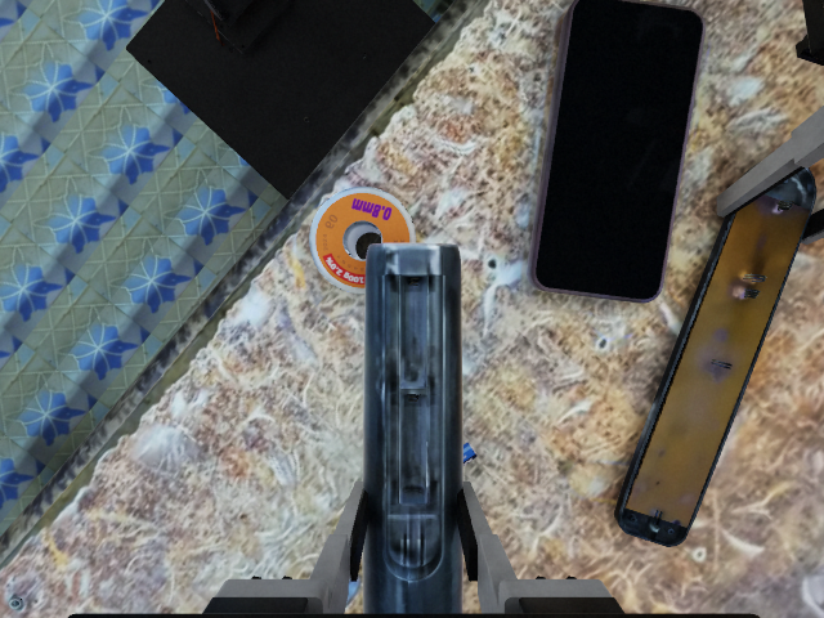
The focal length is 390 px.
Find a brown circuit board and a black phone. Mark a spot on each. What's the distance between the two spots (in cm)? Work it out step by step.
Brown circuit board: at (765, 249), depth ≈ 22.8 cm
Black phone: at (631, 171), depth ≈ 22.2 cm
Difference in the image plane ≈ 9.1 cm
Depth difference = 22.8 - 22.2 = 0.6 cm
Straight-line distance = sqrt(difference in the image plane^2 + depth difference^2) = sqrt(9.1^2 + 0.6^2) = 9.1 cm
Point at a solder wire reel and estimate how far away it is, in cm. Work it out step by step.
Location: (332, 241)
Edge pixels: (320, 272), (395, 197)
Apparent size = sqrt((395 - 320)^2 + (272 - 197)^2) = 106 px
True size ≈ 5.3 cm
Distance from the camera = focal length * true size / apparent size = 390 * 5.3 / 106 = 19.5 cm
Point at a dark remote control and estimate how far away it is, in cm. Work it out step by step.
Location: (403, 429)
Edge pixels: (363, 428), (463, 428)
Apparent size = 463 - 363 = 100 px
True size ≈ 4.3 cm
Distance from the camera = focal length * true size / apparent size = 390 * 4.3 / 100 = 16.8 cm
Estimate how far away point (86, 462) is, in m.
0.25
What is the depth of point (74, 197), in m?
1.24
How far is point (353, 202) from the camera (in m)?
0.20
